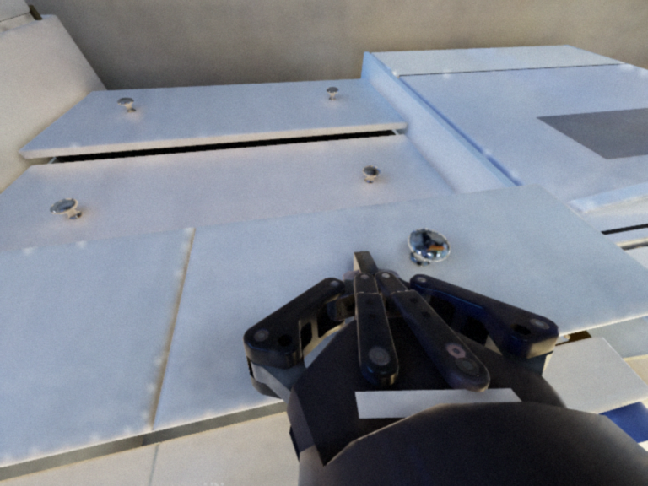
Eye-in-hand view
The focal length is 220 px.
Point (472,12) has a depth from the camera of 69.3 centimetres.
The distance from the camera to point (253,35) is 63.9 centimetres.
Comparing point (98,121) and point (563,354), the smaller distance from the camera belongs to point (563,354).
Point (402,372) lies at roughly 7.1 centimetres from the camera.
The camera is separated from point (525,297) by 16.4 centimetres.
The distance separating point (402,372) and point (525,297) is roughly 15.7 centimetres.
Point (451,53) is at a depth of 68.6 centimetres.
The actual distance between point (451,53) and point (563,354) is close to 87.1 centimetres.
